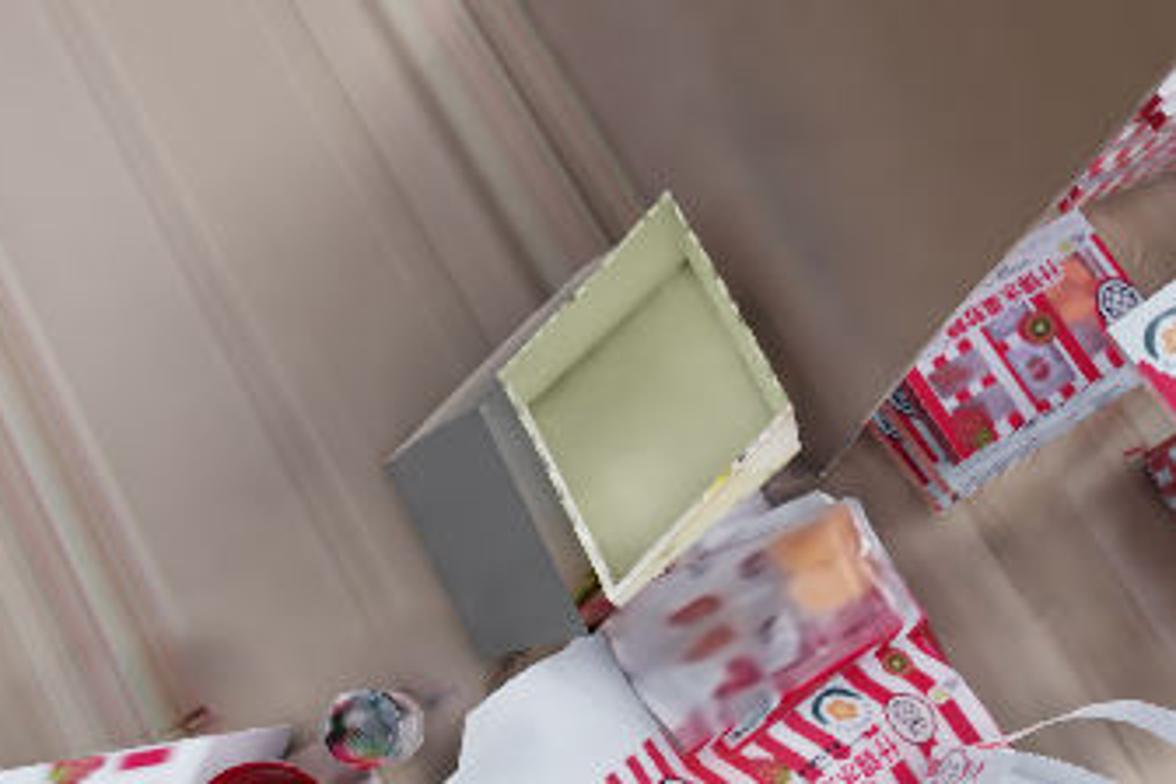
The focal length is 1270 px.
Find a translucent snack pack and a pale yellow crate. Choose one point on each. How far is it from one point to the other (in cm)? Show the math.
Translucent snack pack: pixel (754, 621), depth ≈ 102.6 cm
Pale yellow crate: pixel (642, 439), depth ≈ 95.6 cm
Gap in the image plane ≈ 17.3 cm
Depth gap = 102.6 - 95.6 = 7.0 cm
Straight-line distance = sqrt(gap in the image plane^2 + depth gap^2) = sqrt(17.3^2 + 7.0^2) = 18.7 cm
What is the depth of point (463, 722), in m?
1.066
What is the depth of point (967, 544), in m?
1.088
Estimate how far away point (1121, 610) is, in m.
1.071
